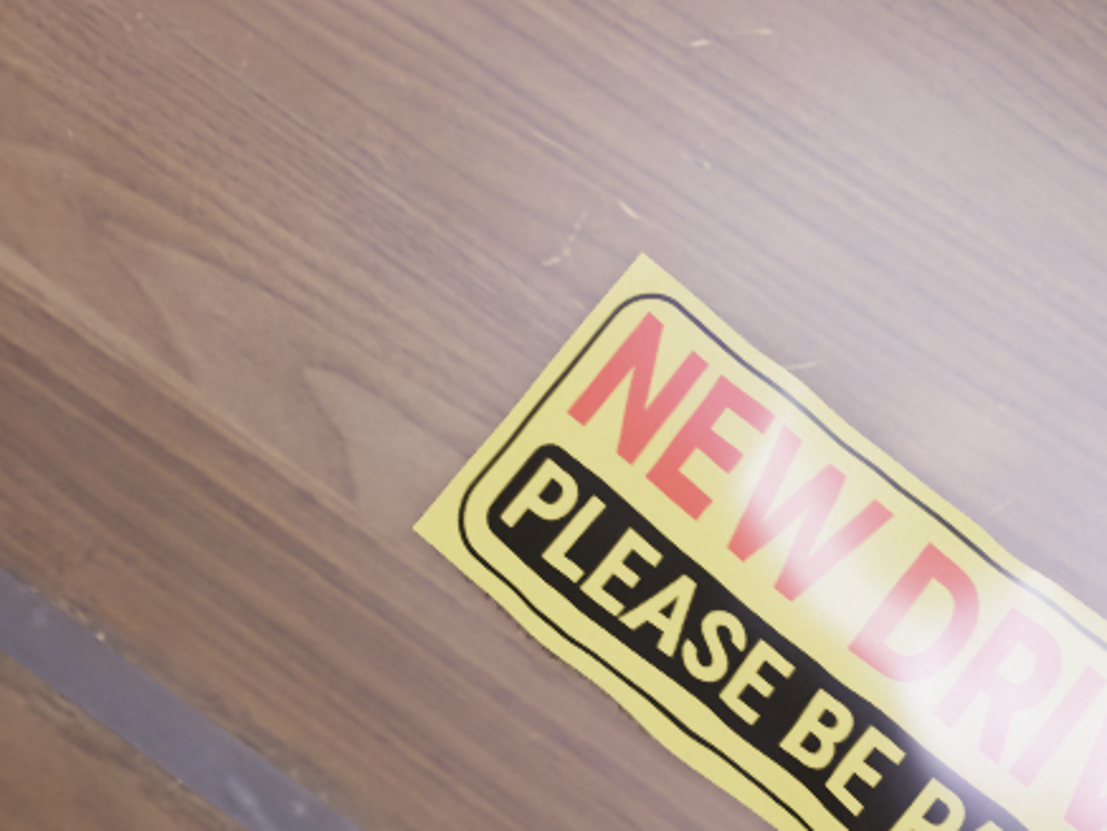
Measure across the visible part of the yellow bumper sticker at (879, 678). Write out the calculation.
Real size ~ 9.9 cm
Edges: (767, 820), (991, 537)
Size in pixels = sqrt((991 - 767)**2 + (820 - 537)**2) = 361 px
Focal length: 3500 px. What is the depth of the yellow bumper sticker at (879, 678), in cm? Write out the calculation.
Depth = focal length * real size / size in pixels = 3500 * 9.9 / 361 = 96.0 cm
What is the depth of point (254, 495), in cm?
97.1
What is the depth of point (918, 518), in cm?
96.9
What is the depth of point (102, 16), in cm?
100.7
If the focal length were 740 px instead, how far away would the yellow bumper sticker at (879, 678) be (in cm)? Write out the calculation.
Depth = focal length * real size / size in pixels = 740 * 9.9 / 361 = 20.3 cm
